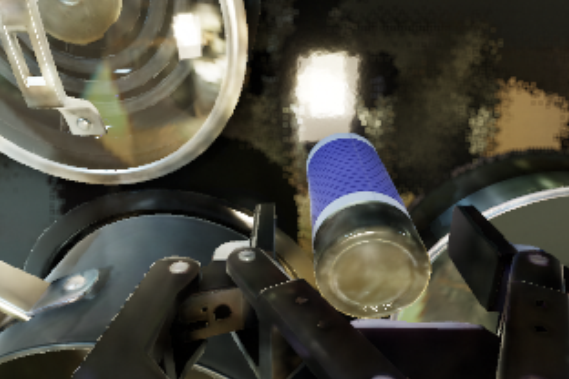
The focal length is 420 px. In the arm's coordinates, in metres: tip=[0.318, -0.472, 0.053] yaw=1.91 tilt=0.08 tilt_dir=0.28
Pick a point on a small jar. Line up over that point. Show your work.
Small jar: pixel (349, 174)
Where the gripper would land: (336, 143)
Offset right in the picture ≈ 0.000 m
Offset up in the picture ≈ 0.008 m, ignoring height (the point only appears below the landing spot because of the viewpoint)
Picture right, in the arm's axes = (cos(yaw), sin(yaw)) = (cos(1.91), sin(1.91)) = (-0.333, 0.943)
Picture up, in the arm's axes = (-sin(yaw), cos(yaw)) = (-0.943, -0.333)
Move = offset right · picture right + offset up · picture up = 0.000 · (-0.333, 0.943) + 0.008 · (-0.943, -0.333) = (-0.008, -0.003) m
New position = tip + move = (0.318, -0.472) + (-0.008, -0.003) = (0.310, -0.475) m
Distance to move = √((-0.008)² + (-0.003)²) = 0.009 m
Lined up already (within 0.02 m)? 0.009 < 0.02, so yes
